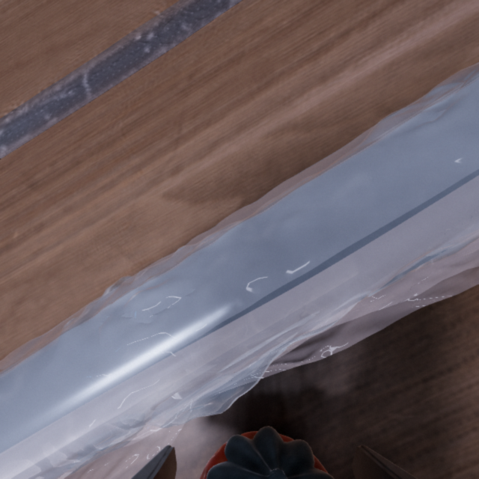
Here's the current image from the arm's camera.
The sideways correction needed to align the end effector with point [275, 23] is 0.9 cm right.
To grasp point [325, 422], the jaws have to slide right.
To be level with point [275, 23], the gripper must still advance 10.8 cm.
